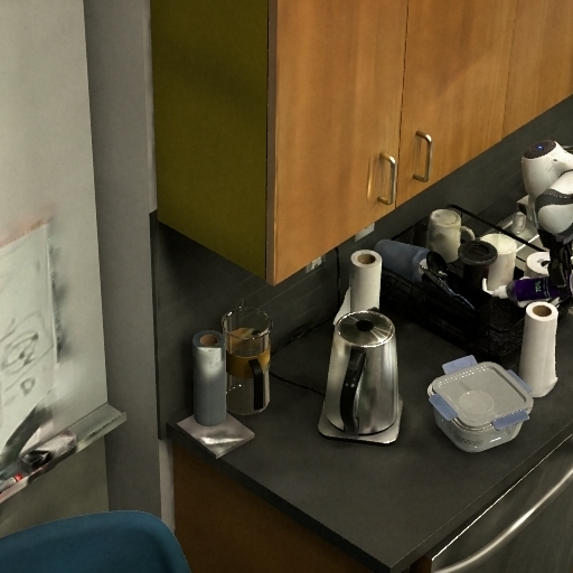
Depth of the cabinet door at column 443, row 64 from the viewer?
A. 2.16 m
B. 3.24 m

B

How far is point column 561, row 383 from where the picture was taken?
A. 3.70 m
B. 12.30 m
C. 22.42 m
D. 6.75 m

A

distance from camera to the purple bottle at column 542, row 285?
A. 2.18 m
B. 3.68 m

B

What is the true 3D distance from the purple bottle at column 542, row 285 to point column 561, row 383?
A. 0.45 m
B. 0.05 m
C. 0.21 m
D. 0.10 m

C

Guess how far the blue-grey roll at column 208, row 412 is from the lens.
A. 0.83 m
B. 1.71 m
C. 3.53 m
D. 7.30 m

C

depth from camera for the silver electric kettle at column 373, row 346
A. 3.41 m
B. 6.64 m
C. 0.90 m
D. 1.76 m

A

